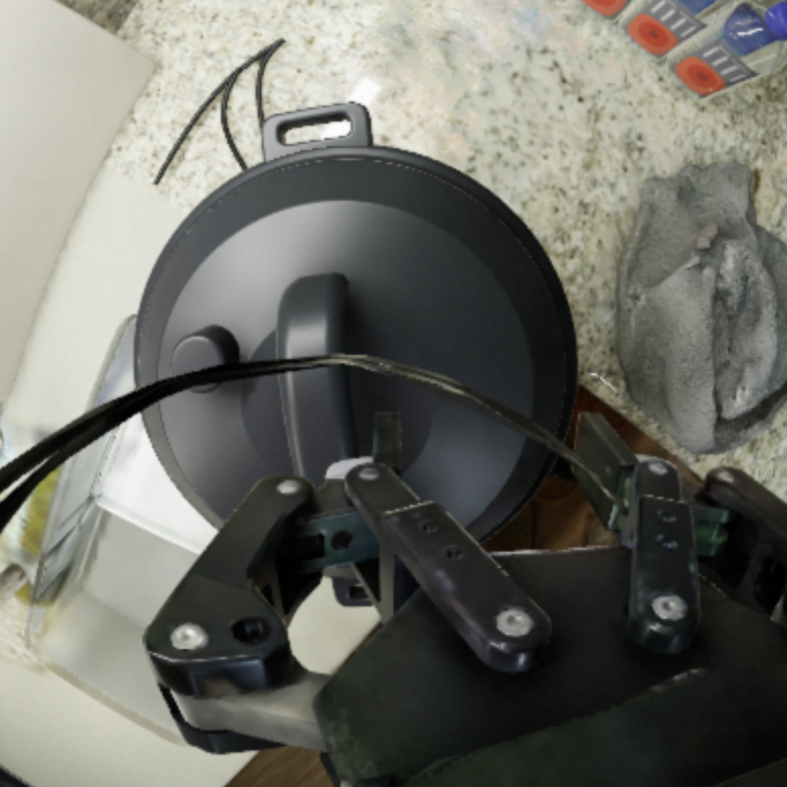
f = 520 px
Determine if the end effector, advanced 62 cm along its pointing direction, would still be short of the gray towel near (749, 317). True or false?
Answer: false
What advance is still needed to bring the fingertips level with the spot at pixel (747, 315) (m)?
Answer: About 0.271 m.
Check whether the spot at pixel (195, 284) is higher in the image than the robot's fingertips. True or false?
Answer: True.
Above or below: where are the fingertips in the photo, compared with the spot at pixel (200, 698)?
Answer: In the photo, the fingertips are above the spot at pixel (200, 698).
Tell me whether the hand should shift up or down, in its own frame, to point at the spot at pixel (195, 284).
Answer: In the end effector's frame, pointing straight at the spot at pixel (195, 284) requires the gripper to move up.
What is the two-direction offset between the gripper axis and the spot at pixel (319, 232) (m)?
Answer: The in-plane displacement from the gripper axis to the spot at pixel (319, 232) amounts to 0.067 m to the left and 0.060 m up.
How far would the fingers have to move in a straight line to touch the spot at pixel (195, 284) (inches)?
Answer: Looks like 6.9 in.
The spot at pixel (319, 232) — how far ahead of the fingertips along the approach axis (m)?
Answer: Approx. 0.104 m.
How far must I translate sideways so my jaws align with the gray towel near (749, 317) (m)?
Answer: For the gray towel near (749, 317): 0.312 m to the right.
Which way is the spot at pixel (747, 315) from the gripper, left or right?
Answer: Right, judging by the image.
